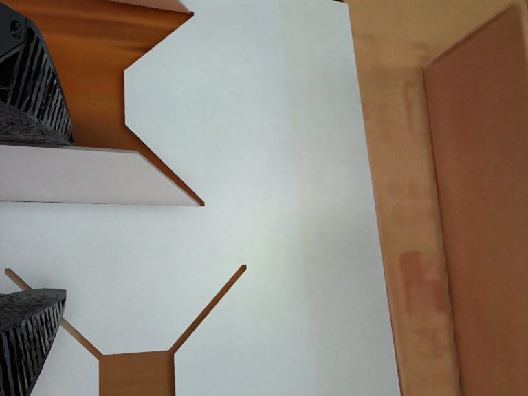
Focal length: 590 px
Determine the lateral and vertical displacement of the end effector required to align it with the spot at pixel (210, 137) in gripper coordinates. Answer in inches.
Right: 1.7 in, up: 1.3 in
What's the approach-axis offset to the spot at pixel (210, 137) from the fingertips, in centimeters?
4.2 cm
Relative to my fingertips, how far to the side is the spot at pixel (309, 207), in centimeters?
Right: 8.1 cm
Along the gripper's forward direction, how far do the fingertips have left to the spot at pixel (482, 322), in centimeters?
6.4 cm
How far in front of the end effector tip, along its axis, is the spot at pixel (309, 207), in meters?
0.056 m
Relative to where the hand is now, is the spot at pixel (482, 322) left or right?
Right
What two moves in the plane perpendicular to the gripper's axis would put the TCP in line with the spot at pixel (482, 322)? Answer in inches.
Right: 6.0 in, down: 1.7 in
